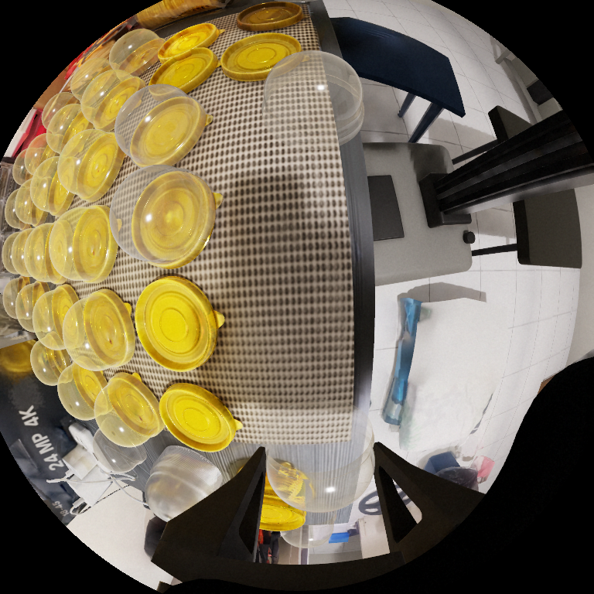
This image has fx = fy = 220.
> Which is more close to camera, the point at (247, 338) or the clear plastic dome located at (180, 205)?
the clear plastic dome located at (180, 205)
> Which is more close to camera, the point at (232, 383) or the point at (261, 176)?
the point at (261, 176)
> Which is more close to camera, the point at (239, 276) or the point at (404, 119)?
the point at (239, 276)
